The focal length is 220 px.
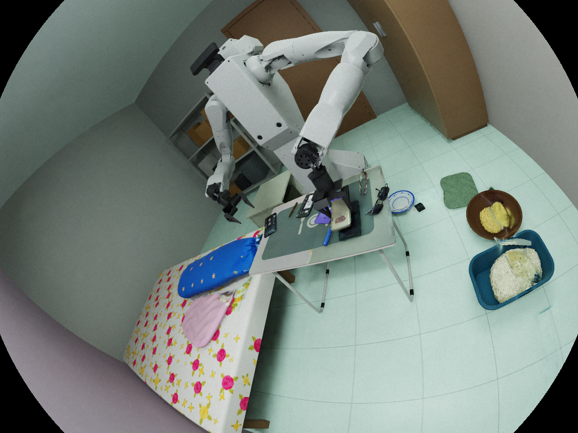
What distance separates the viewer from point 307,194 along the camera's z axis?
0.986 m

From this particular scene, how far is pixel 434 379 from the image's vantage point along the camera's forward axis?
54.5 cm

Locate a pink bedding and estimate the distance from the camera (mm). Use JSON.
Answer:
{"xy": [200, 316], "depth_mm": 1040}

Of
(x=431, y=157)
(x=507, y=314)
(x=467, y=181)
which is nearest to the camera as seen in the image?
(x=507, y=314)

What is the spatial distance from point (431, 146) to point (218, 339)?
6.556ft

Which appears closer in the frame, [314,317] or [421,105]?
[314,317]

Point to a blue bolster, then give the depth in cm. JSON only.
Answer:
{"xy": [194, 283], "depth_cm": 117.6}

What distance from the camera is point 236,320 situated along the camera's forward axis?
36.53 inches

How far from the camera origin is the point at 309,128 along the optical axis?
1.837 feet

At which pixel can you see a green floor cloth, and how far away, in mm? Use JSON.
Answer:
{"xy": [464, 185], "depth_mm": 1004}

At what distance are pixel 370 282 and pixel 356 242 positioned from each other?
0.592 meters

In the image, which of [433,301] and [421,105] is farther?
[421,105]

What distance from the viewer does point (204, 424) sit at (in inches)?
21.85

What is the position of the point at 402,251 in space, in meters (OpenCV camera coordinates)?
(0.635, 0.195, 1.082)

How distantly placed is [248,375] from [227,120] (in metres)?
1.301

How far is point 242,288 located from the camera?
107.0 cm

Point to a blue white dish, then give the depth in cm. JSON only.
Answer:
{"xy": [405, 203], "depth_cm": 127.8}

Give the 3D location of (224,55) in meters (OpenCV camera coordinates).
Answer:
(-0.313, -0.787, 0.813)

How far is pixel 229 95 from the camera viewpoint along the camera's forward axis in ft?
2.716

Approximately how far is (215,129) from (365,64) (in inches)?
34.20

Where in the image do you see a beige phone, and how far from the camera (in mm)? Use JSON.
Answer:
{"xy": [341, 212], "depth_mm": 679}

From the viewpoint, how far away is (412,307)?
0.838m

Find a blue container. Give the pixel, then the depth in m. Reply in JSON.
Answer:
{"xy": [506, 277], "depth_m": 0.527}
